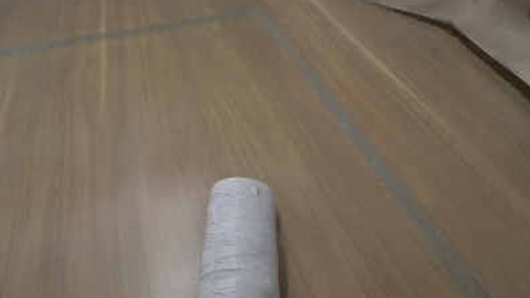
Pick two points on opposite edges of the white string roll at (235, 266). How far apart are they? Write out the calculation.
Physical span ≈ 4.7 cm
Opposite edges: (199, 266), (278, 266)
Span in the image = 278 - 199 = 79 px
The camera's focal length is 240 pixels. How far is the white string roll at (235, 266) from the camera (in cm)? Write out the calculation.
Depth = focal length * physical span / span in the image = 240 * 4.7 / 79 = 14.3 cm
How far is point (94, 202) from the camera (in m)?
0.206
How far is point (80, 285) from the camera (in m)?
0.171
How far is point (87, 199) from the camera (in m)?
0.207
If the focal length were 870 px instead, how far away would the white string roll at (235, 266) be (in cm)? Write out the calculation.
Depth = focal length * physical span / span in the image = 870 * 4.7 / 79 = 51.8 cm
